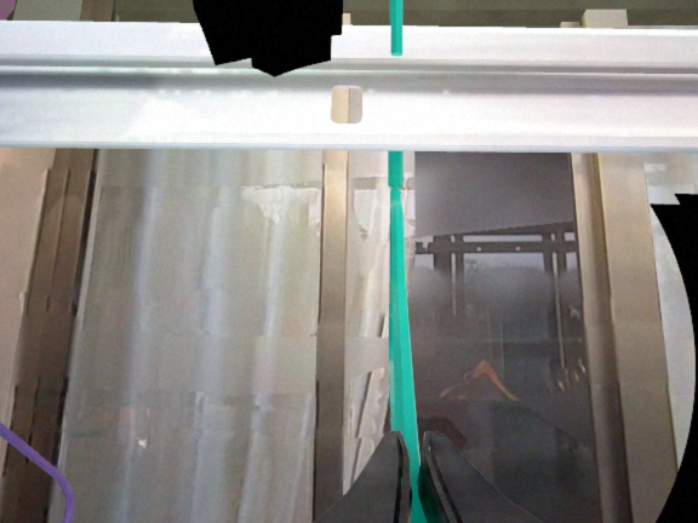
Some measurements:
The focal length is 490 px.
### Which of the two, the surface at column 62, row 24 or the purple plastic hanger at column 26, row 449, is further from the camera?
purple plastic hanger at column 26, row 449

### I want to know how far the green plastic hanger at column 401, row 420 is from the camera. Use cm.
11.8

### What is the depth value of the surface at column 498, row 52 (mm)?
226

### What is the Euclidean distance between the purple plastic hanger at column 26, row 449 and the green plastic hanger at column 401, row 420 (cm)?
30.9

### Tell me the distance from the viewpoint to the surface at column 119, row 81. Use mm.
243

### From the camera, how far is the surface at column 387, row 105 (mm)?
233

